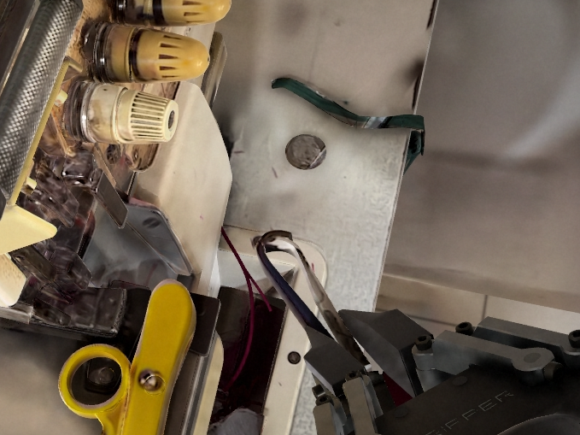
- Under 90cm from the camera, the round coin like disc seen at column 299, row 148?
- yes
- Need depth of the yellow thread snips seen at column 135, row 432 from the camera.
- It's about 33.9cm away.
- in the picture how much farther away the green strip seen at column 345, row 117 is than the surface at column 152, row 366
- Close to 17.4cm.
- I want to know how far the surface at column 103, row 38 is from the camera.
- 34.2cm, roughly.
